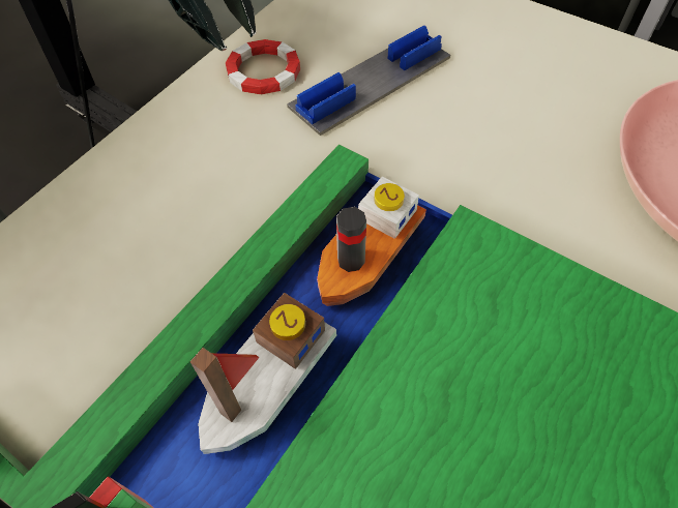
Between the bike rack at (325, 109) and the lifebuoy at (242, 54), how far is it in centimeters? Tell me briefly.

Approximately 10.7 cm.

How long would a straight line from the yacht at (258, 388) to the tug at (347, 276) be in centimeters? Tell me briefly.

Around 8.4 cm, point to point.

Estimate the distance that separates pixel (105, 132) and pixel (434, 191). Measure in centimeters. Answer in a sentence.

I'd say 136.7 cm.

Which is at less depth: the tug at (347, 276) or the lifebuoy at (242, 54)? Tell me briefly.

The tug.

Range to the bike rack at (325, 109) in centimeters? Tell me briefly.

Depth: 43.9 cm.

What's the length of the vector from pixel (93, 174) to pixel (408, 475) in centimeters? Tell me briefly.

Close to 30.9 cm.

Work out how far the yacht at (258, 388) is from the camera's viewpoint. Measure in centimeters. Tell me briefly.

30.6 cm from the camera.

